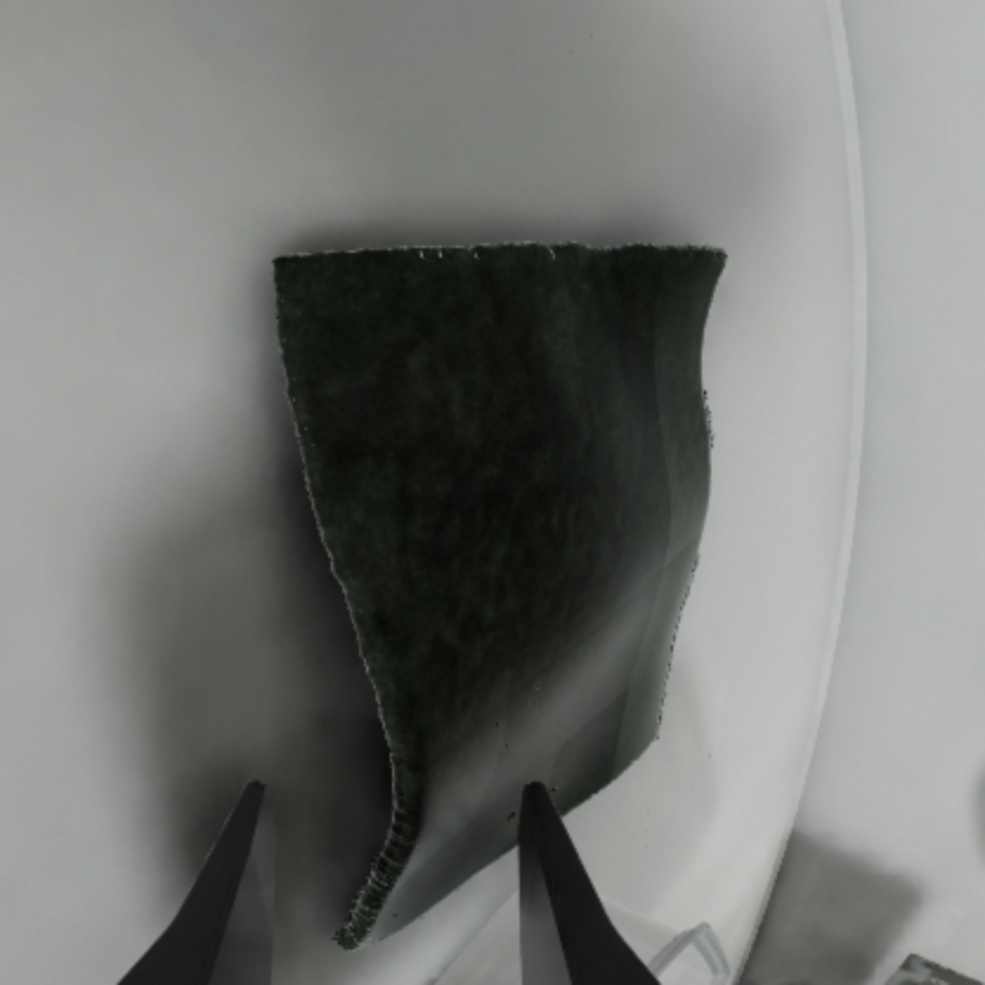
**Question:** How close are the fingertips to the dark green cloth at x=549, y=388, distance-wise?
a) 12.0 inches
b) 1.4 inches
c) 5.9 inches
d) 2.9 inches
**Answer:** d

**Question:** How far is the fingertip position from the spot at x=433, y=416?
a) 1.1 inches
b) 2.3 inches
**Answer:** b

**Question:** Required end-effector translation to the spot at x=641, y=152?
a) left: 2.1 inches / down: 4.0 inches / forward: 3.3 inches
b) left: 2.1 inches / up: 4.0 inches / forward: 3.3 inches
c) right: 2.1 inches / down: 4.0 inches / forward: 3.3 inches
d) right: 2.1 inches / up: 4.0 inches / forward: 3.3 inches
**Answer:** d

